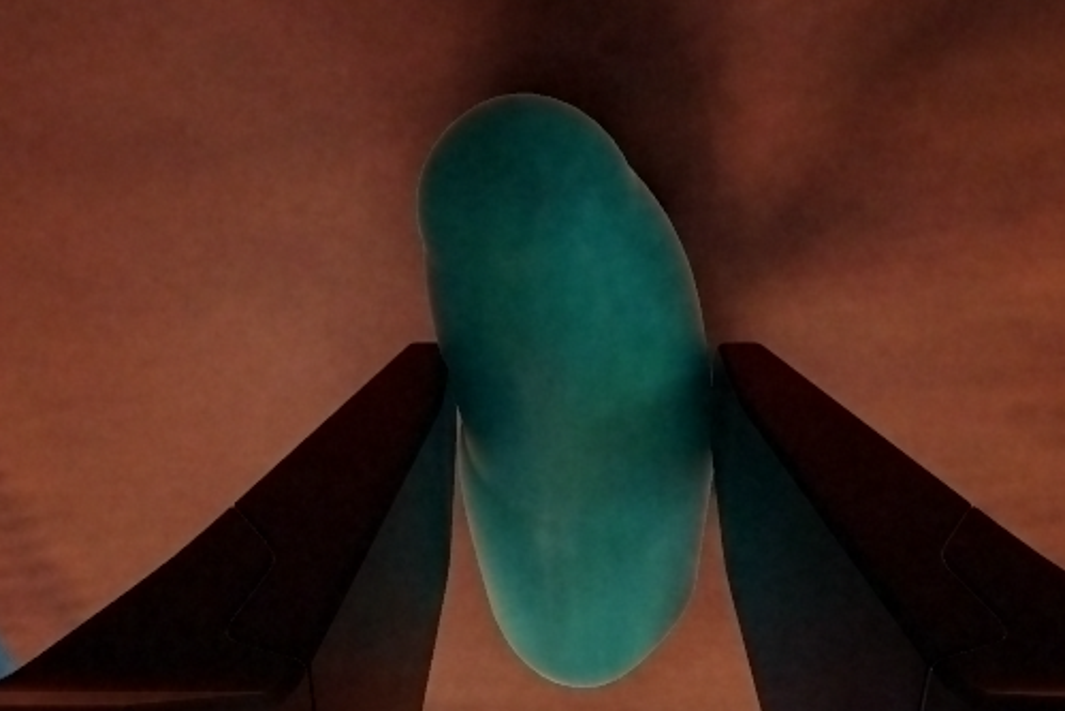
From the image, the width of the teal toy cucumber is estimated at 2.3 cm.
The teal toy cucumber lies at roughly 9.8 cm from the camera.
